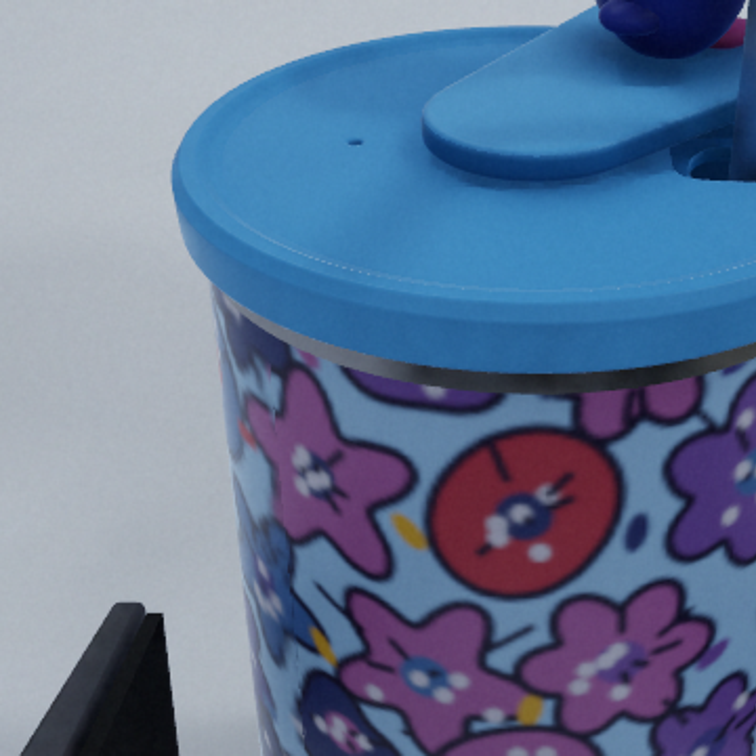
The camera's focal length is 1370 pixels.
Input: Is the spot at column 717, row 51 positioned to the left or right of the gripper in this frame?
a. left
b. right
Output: b
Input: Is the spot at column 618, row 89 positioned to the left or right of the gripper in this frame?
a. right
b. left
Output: a
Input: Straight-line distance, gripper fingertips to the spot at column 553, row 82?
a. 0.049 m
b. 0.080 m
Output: b
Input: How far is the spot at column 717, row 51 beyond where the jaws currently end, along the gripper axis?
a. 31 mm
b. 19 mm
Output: b
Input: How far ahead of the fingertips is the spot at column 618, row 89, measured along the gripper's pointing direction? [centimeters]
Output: 0.6 cm
